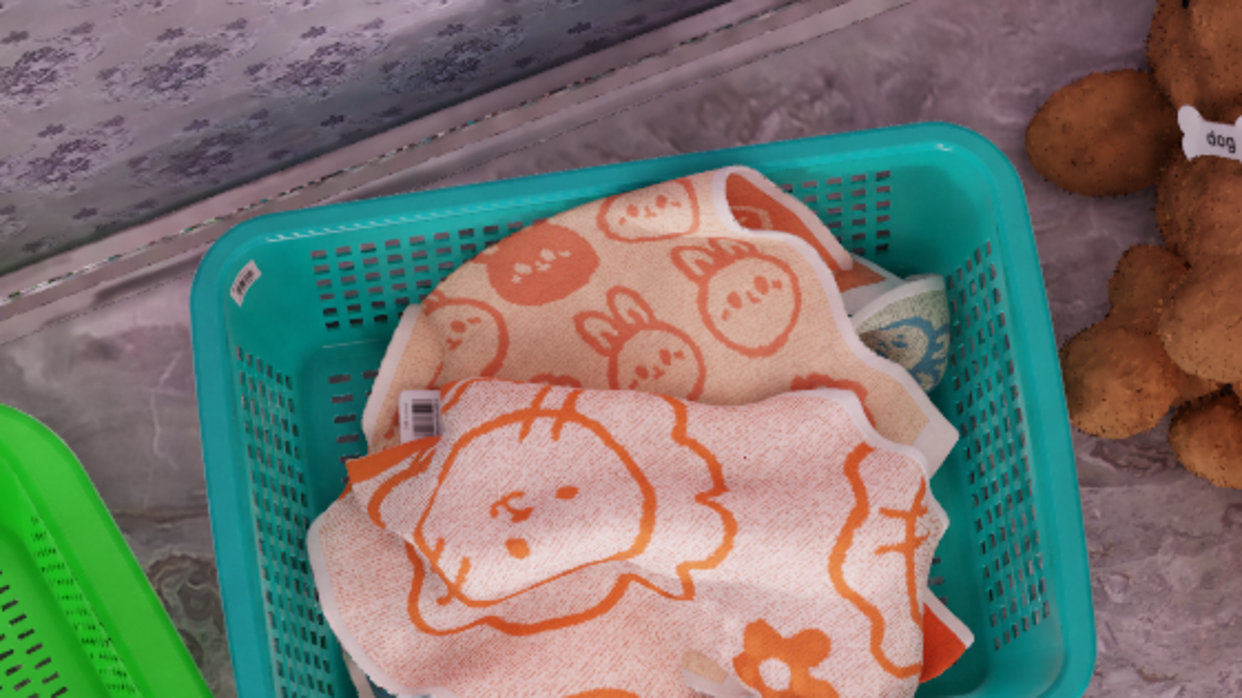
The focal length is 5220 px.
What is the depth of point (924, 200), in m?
2.24
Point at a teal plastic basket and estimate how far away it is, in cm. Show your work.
Pixel: (1057, 661)
Opposite edges: (212, 536), (1069, 413)
Size in the image = √((1069 − 212)² + (536 − 413)²) = 866 px
True size ≈ 36.0 cm
Distance from the camera = focal length × true size / size in the image = 5220 × 36.0 / 866 = 217.0 cm
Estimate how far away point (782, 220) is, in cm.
223.4
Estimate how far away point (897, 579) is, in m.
2.18
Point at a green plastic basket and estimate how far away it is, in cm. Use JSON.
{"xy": [118, 643], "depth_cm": 216.9}
